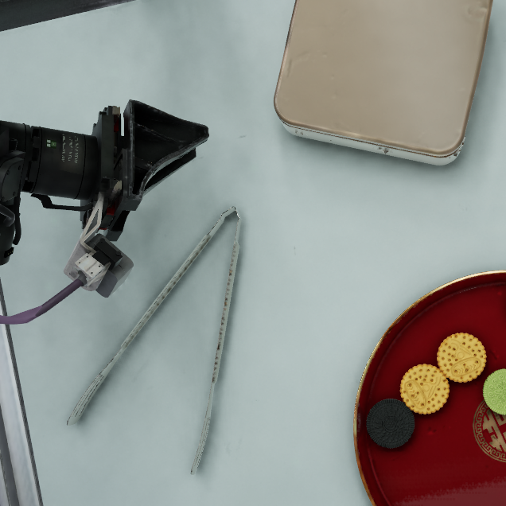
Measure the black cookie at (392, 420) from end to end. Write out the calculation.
True span ≈ 4.6 cm
Edge pixels: (373, 440), (407, 406)
Span in pixels = √((407 − 373)² + (440 − 406)²) = 48 px
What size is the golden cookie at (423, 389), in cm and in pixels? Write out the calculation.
True span ≈ 4.8 cm
Edge pixels: (407, 406), (442, 371)
Span in pixels = √((442 − 407)² + (406 − 371)²) = 49 px
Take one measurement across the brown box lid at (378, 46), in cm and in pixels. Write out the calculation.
True span ≈ 18.9 cm
Edge pixels: (288, 28), (480, 68)
Span in pixels = √((480 − 288)² + (68 − 28)²) = 196 px
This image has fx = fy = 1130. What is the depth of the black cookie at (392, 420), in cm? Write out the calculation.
Depth = focal length × true span ÷ span in pixels = 1130 × 4.6 ÷ 48 = 108.3 cm
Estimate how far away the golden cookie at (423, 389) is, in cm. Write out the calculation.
Depth = focal length × true span ÷ span in pixels = 1130 × 4.8 ÷ 49 = 110.7 cm
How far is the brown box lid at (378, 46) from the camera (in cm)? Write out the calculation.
Depth = focal length × true span ÷ span in pixels = 1130 × 18.9 ÷ 196 = 109.0 cm
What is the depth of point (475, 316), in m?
1.114
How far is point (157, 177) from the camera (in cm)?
102.7
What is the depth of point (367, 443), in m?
1.103
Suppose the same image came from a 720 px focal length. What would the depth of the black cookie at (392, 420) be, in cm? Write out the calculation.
Depth = focal length × true span ÷ span in pixels = 720 × 4.6 ÷ 48 = 69.0 cm
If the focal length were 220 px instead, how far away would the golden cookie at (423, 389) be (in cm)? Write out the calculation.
Depth = focal length × true span ÷ span in pixels = 220 × 4.8 ÷ 49 = 21.6 cm
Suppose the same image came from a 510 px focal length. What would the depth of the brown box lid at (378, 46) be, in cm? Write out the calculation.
Depth = focal length × true span ÷ span in pixels = 510 × 18.9 ÷ 196 = 49.2 cm
